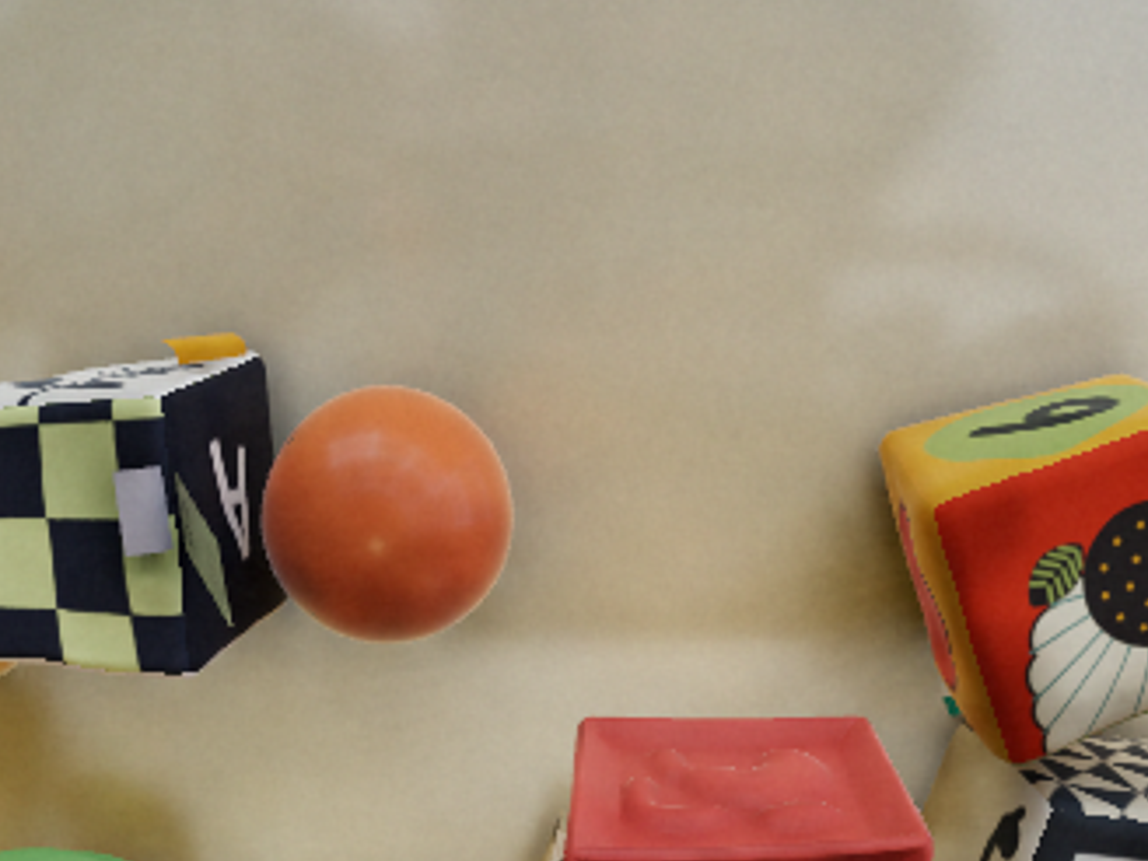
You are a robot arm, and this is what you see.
<question>need width of the orange ball near (348, 523)
Give it in inches.</question>
<answer>About 2.6 inches.</answer>
<question>Q: distance between the orange ball near (348, 523) and the picture cube near (1041, 554) in inches?</question>
<answer>About 6.6 inches.</answer>
